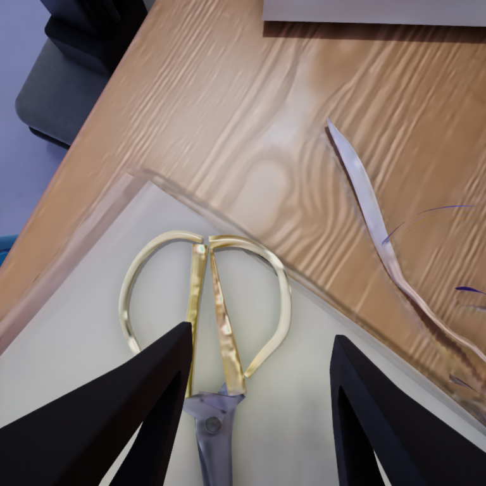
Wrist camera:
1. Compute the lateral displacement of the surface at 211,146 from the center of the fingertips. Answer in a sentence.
The sideways correction needed to align the end effector with the surface at 211,146 is 36 mm to the left.
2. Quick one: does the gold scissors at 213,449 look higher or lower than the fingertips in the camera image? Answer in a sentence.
The gold scissors at 213,449 is lower in the camera image.
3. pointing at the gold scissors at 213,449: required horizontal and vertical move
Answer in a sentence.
Depth aside, aligning with the gold scissors at 213,449 needs a move of 24 mm to the left and 102 mm down.
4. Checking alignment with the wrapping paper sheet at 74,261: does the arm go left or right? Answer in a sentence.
To bring the tool in line with the wrapping paper sheet at 74,261, nudge it left.
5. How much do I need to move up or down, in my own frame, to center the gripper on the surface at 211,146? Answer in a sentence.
The up/down offset of the surface at 211,146 from the tool axis, in the end effector's frame, is 33 mm up.
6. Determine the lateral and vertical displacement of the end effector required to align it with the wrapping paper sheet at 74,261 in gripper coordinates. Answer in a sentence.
To line the gripper up with the wrapping paper sheet at 74,261 in its own frame, it should move 108 mm to the left and 23 mm down.
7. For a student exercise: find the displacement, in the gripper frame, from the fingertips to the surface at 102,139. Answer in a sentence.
The fingertips will meet the surface at 102,139 after a gripper-frame move of 99 mm to the left, 36 mm up and 121 mm forward.
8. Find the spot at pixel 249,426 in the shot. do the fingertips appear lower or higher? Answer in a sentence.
In the shot, the fingertips appear higher than the spot at pixel 249,426.
